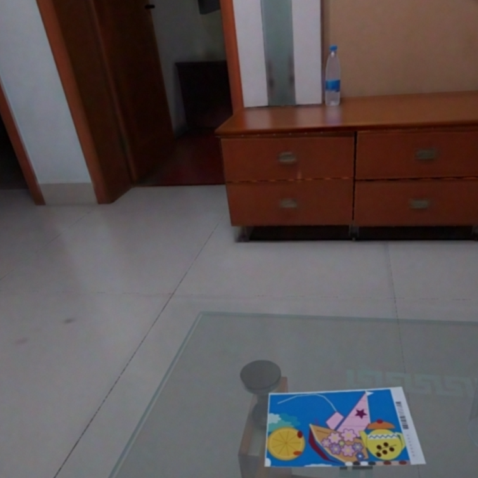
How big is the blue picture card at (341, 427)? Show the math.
True size ≈ 16.8 cm
Opposite edges: (266, 431), (413, 425)
Size in pixels = sqrt((413 - 266)^2 + (431 - 425)^2) = 147 px
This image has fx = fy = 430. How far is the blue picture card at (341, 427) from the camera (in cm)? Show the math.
Distance = focal length * true size / size in pixels = 430 * 16.8 / 147 = 49.1 cm
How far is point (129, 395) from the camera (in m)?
1.158
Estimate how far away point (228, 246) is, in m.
1.881
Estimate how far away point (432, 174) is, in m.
1.598
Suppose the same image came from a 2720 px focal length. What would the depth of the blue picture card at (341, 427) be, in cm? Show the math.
Distance = focal length * true size / size in pixels = 2720 * 16.8 / 147 = 310.9 cm
